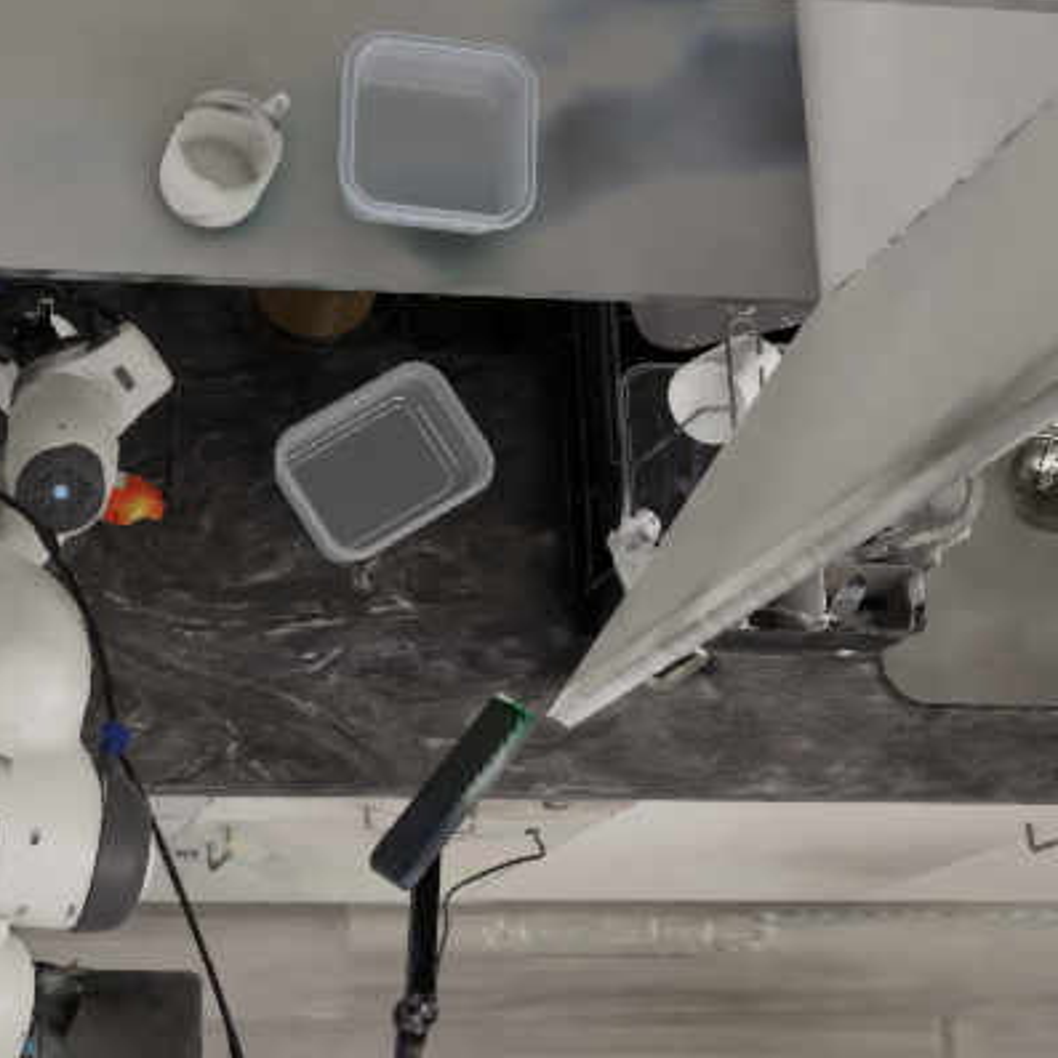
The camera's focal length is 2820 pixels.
I'm wondering whether the white cup at (214, 161) is less wide than 0.04 m. no
